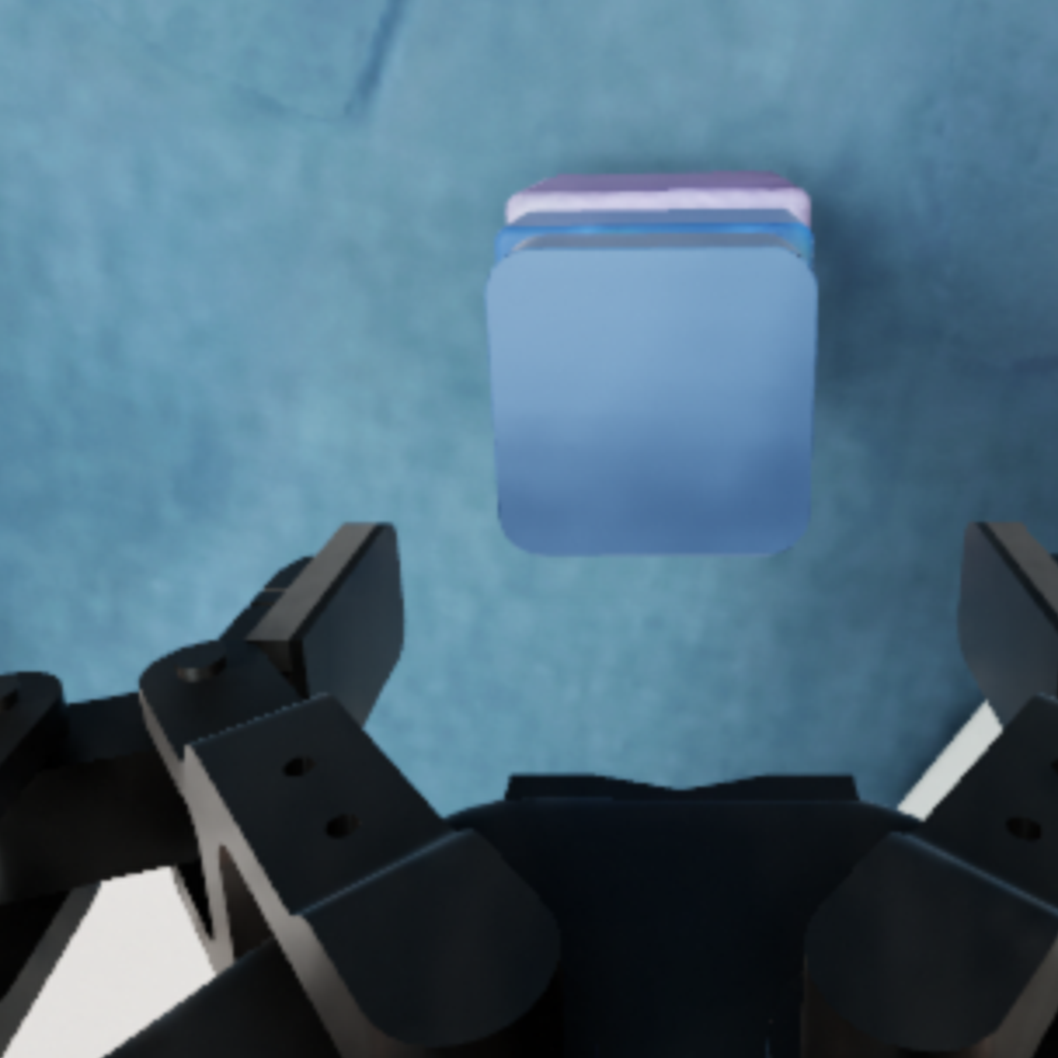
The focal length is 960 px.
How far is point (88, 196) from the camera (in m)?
0.292
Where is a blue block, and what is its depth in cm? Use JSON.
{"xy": [662, 447], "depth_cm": 18.1}
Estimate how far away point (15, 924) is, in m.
0.094
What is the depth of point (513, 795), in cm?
8.5
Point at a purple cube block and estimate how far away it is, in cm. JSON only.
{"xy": [777, 196], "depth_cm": 21.9}
